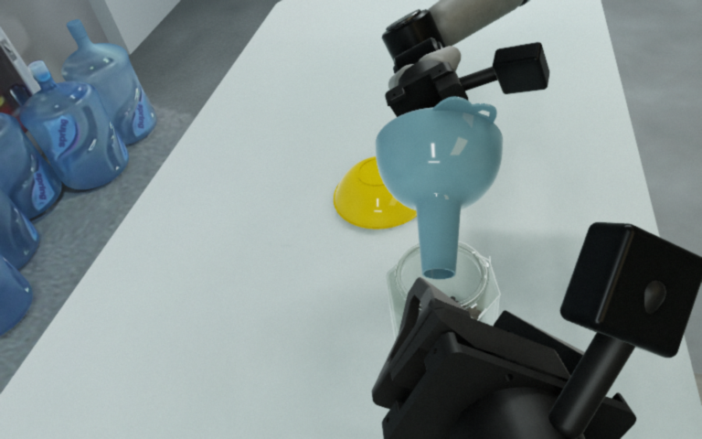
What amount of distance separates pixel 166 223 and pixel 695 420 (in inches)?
29.12

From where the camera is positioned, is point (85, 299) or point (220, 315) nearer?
point (220, 315)

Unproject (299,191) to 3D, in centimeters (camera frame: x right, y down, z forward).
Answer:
(-8.4, -4.5, 84.8)

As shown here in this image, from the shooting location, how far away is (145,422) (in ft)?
1.971

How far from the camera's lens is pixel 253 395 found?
605 mm

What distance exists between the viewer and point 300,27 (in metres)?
1.279

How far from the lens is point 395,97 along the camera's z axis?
1.544 feet

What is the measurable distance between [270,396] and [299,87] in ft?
2.218

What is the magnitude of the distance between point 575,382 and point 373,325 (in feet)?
1.487

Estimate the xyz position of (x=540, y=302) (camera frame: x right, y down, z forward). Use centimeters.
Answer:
(23.2, 10.1, 63.9)

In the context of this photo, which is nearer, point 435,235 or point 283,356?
point 435,235

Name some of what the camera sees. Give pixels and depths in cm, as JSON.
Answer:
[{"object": "water jug", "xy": [69, 119], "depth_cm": 193.5}, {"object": "blue funnel", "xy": [440, 183], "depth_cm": 37.8}]

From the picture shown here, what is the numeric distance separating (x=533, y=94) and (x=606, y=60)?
0.177m

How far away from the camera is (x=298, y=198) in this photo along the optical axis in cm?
83.6

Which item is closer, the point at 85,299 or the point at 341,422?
the point at 341,422

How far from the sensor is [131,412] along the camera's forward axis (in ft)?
2.006

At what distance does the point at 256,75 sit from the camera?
3.744 feet

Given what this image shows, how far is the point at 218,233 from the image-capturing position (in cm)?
80.5
